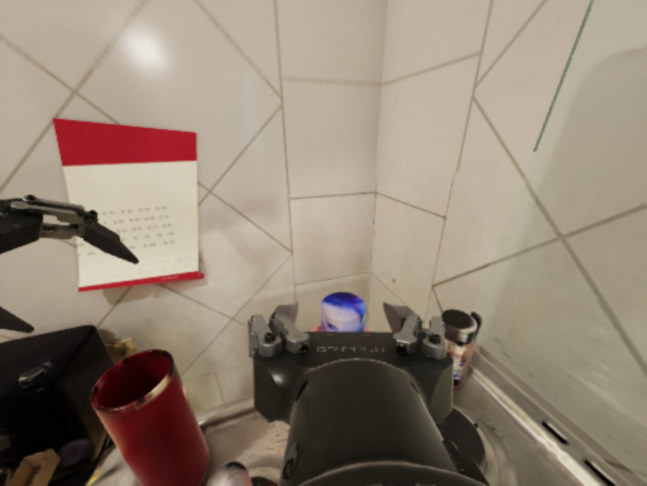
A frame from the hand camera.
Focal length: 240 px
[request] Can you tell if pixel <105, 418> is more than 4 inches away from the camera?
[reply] Yes
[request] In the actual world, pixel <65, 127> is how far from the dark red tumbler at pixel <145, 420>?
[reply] 28.0 inches
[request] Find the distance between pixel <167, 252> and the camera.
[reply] 28.6 inches
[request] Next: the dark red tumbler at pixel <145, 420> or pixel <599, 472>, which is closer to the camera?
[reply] The dark red tumbler at pixel <145, 420>
